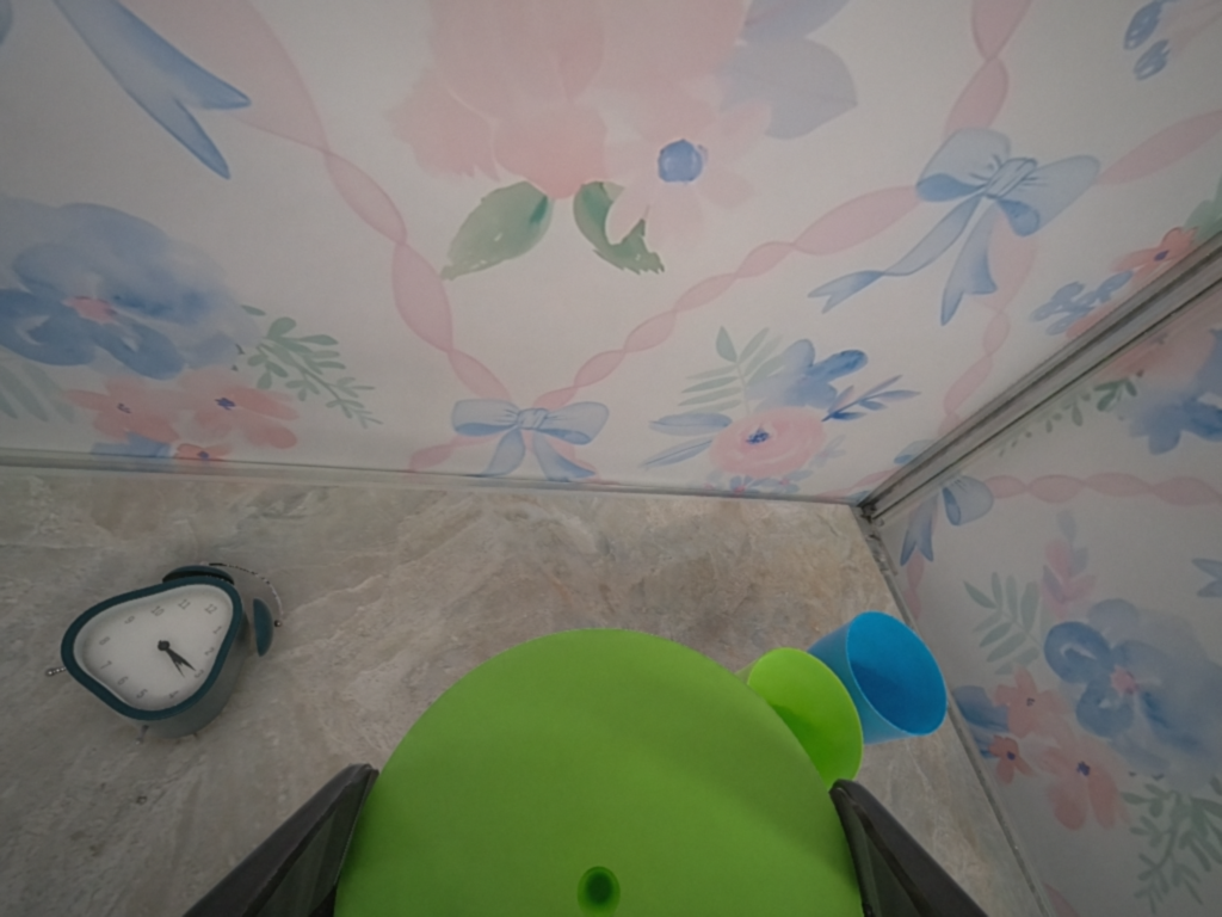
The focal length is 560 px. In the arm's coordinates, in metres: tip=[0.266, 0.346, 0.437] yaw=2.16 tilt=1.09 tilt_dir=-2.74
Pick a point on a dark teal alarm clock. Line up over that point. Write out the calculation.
Dark teal alarm clock: pixel (149, 663)
Where the gripper would land: (401, 866)
Offset right in the image ≈ -0.171 m
Offset up in the image ≈ 0.090 m
Image right, in the arm's axes = (cos(yaw), sin(yaw)) = (cos(2.16), sin(2.16)) = (-0.556, 0.831)
Image up, in the arm's axes = (-sin(yaw), cos(yaw)) = (-0.831, -0.556)
Move = offset right × image right + offset up × image up = -0.171 × (-0.556, 0.831) + 0.090 × (-0.831, -0.556) = (0.020, -0.192) m
Goal = tip + move = (0.266, 0.346) + (0.020, -0.192) = (0.286, 0.154) m
Length of the move = √(0.020² + (-0.192)²) = 0.193 m
Lined up before moving (within 0.02 m)? 0.193 ≥ 0.02, so no
